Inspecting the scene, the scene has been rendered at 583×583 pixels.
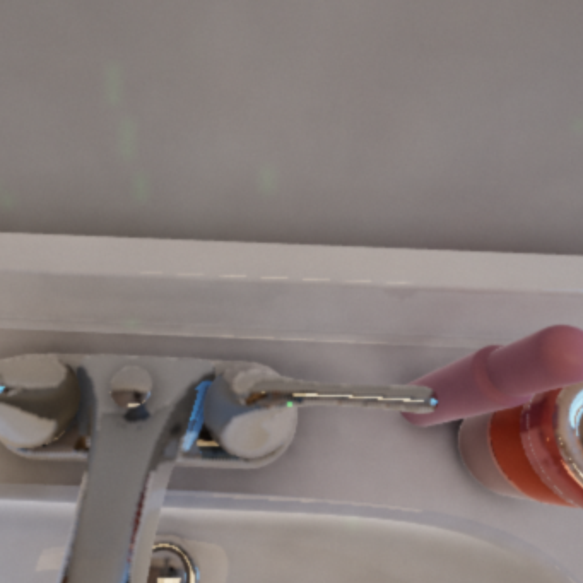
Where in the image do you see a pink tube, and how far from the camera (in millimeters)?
[510,371], 144 millimeters

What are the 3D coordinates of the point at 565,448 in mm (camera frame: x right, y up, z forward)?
(88, -52, 154)

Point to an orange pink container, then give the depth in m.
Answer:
[503, 476], 0.189 m

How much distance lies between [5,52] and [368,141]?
0.11 m

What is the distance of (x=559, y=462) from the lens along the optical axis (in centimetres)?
15.5

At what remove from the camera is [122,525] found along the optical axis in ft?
0.45

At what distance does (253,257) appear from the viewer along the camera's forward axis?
180 millimetres

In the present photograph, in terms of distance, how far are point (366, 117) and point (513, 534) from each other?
198 mm

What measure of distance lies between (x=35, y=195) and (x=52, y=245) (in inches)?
0.85

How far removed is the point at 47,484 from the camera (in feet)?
0.61

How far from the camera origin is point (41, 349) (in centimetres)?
20.8

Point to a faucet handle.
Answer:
(33, 407)

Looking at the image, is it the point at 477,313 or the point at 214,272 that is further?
the point at 477,313

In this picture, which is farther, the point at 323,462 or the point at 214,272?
the point at 323,462

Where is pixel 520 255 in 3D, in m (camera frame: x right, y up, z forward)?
(0.096, 0.016, 0.199)

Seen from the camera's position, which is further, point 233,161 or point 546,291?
point 546,291

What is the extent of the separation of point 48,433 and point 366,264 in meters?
0.16

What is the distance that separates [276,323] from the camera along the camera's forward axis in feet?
0.72

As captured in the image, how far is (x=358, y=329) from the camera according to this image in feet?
0.75

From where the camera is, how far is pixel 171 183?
0.16 metres
